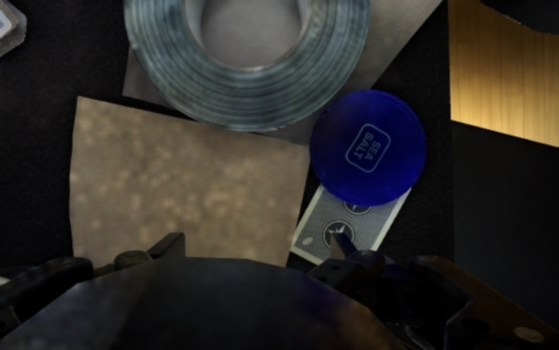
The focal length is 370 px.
- Please report the distance between the fingertips and the blue-grey tape roll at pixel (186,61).
- It measures 12.6 cm.
- Looking at the wrist camera feed, what's the up/down separation between the blue round lid at pixel (386,136) and the gripper's pointing line?
- Target offset 5.4 cm up.
- Am I, at my fingertips, closer than 30 cm to the point at (256,3)?
- Yes.
